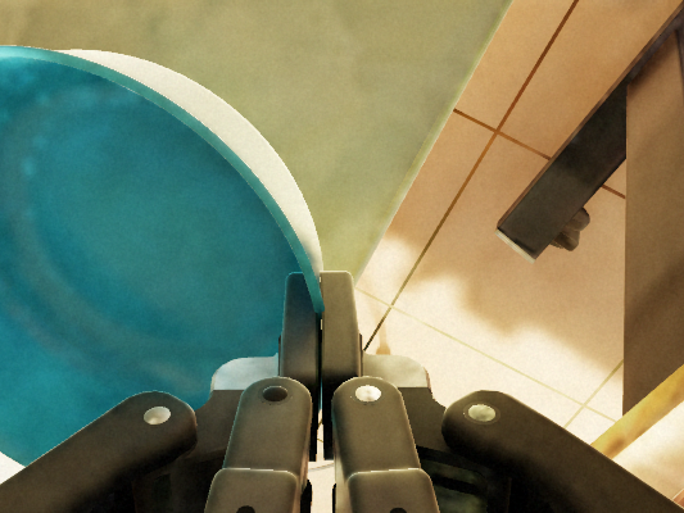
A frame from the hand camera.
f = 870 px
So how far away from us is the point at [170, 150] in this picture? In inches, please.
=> 8.1 inches.
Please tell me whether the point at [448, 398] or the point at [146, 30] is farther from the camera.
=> The point at [448, 398].
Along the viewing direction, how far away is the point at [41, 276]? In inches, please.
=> 9.2 inches.
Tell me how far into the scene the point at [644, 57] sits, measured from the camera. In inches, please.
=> 40.0 inches.
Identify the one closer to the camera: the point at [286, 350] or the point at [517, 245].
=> The point at [286, 350].
